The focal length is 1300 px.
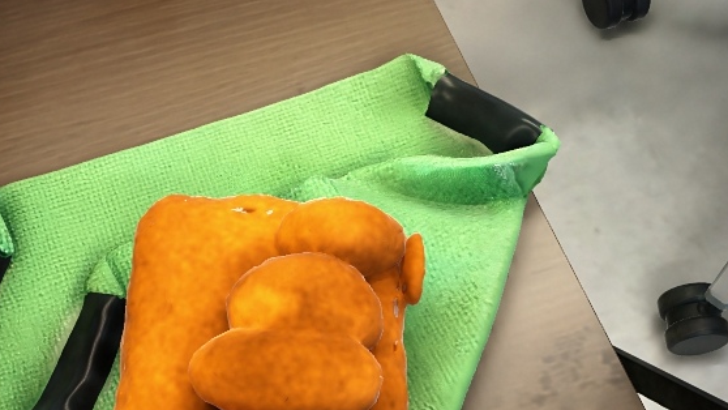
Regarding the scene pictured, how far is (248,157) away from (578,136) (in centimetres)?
91.6

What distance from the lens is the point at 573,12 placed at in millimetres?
1450

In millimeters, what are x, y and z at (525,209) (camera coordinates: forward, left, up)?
(505, -63, -2)

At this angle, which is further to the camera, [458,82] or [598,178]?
[598,178]

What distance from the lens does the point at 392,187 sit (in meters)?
0.492

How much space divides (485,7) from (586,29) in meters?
0.114

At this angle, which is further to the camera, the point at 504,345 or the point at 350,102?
the point at 350,102

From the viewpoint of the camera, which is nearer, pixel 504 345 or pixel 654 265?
pixel 504 345

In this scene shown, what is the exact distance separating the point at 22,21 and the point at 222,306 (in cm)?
17.3

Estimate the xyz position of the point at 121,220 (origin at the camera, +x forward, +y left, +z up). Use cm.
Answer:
(48.2, 9.0, -0.6)

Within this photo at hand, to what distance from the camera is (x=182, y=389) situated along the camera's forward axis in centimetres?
40.4

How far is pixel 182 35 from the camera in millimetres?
526

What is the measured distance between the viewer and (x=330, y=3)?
54.0 cm

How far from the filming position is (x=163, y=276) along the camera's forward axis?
421 mm

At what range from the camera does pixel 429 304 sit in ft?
1.544

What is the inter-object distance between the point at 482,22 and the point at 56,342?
103.0cm

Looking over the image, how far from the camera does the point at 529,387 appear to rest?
1.547 feet

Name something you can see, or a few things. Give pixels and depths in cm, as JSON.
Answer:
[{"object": "grey office chair", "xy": [699, 299], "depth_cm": 122.8}]
